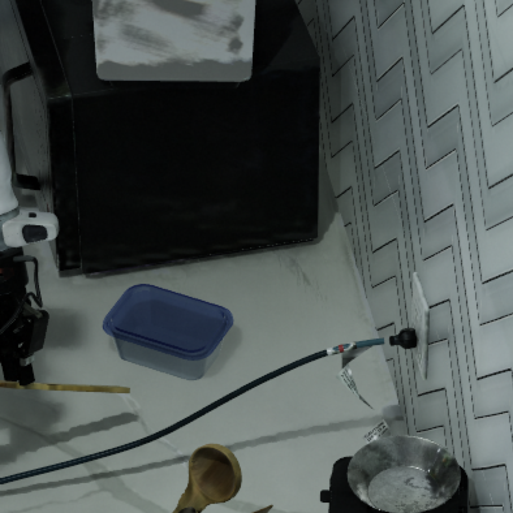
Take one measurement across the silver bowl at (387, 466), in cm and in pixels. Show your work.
Real size ≈ 13.5 cm
Edges: (347, 475), (460, 475)
Size in the image = 460 − 347 = 113 px
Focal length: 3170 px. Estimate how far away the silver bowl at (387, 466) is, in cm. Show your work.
Distance from the camera = focal length × real size ÷ size in the image = 3170 × 13.5 ÷ 113 = 378.7 cm
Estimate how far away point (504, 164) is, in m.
3.460
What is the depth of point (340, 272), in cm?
451.7
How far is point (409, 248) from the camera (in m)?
4.096
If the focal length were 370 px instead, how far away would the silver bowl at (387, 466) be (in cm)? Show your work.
Distance from the camera = focal length × real size ÷ size in the image = 370 × 13.5 ÷ 113 = 44.2 cm
